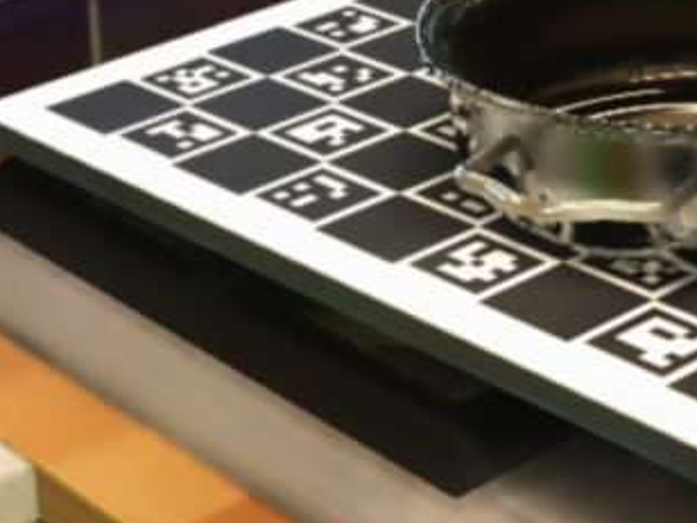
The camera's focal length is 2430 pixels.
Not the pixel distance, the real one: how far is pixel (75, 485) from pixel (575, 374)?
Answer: 10.3 cm.
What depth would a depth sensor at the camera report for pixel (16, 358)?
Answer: 46.2 cm.
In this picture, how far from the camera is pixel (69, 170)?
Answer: 45.2 cm.
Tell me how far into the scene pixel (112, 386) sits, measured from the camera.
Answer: 44.9 cm.
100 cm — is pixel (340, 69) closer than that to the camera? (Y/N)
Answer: Y.
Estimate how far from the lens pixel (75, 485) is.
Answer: 42.4 cm.
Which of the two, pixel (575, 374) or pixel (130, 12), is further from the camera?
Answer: Pixel (130, 12).
